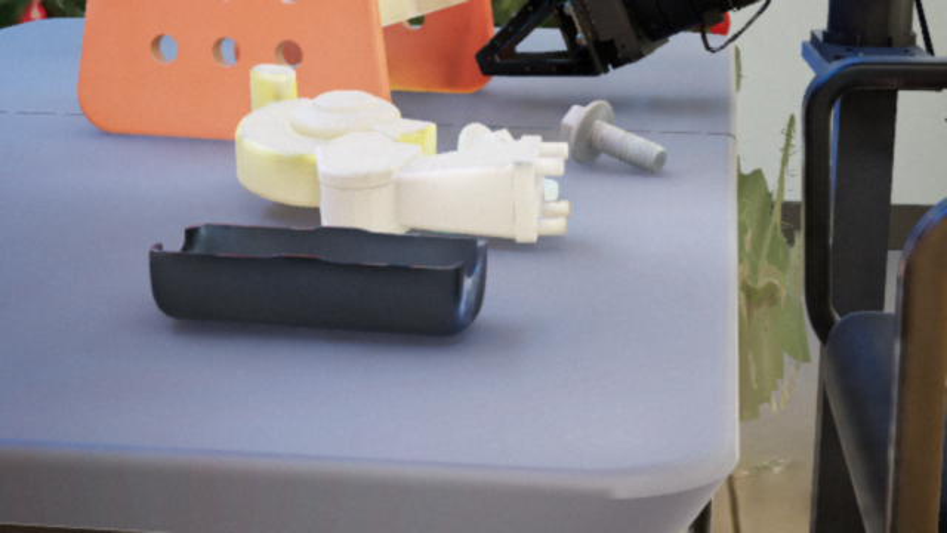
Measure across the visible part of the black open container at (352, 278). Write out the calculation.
Real size ≈ 11.0 cm
Edge pixels: (149, 265), (485, 288)
Apparent size = √((485 - 149)² + (288 - 265)²) = 337 px
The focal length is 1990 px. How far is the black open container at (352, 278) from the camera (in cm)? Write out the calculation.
Depth = focal length × real size / apparent size = 1990 × 11.0 / 337 = 65.0 cm
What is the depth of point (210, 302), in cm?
64.9
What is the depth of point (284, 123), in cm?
86.0
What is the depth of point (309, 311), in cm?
64.3
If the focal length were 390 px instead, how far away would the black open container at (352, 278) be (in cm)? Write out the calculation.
Depth = focal length × real size / apparent size = 390 × 11.0 / 337 = 12.7 cm
